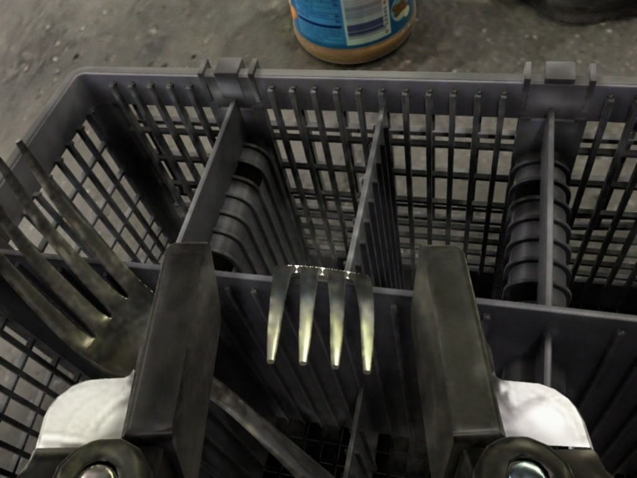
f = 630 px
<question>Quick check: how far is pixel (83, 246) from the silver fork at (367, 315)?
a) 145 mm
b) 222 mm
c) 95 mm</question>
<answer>a)</answer>
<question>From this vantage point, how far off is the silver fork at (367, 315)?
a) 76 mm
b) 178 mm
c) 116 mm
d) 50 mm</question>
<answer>c)</answer>
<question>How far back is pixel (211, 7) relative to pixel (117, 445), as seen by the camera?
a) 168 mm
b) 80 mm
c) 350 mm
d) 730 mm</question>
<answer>c)</answer>
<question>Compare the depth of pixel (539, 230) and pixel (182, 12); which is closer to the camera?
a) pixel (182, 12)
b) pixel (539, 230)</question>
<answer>b)</answer>
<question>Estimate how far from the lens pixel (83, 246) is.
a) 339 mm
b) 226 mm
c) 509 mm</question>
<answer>b)</answer>
